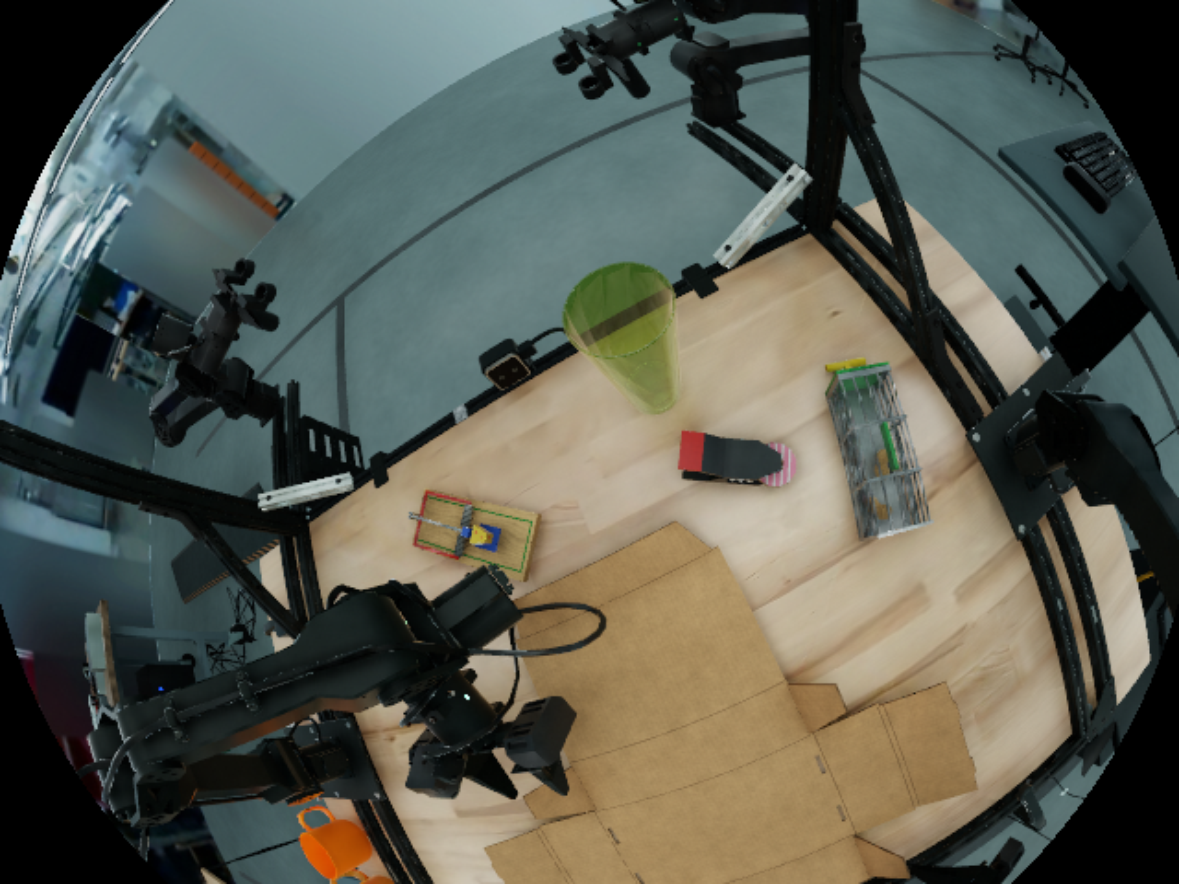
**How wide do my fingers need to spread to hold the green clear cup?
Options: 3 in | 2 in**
3 in

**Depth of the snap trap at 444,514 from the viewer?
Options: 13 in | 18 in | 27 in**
18 in

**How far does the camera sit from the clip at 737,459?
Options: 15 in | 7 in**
15 in

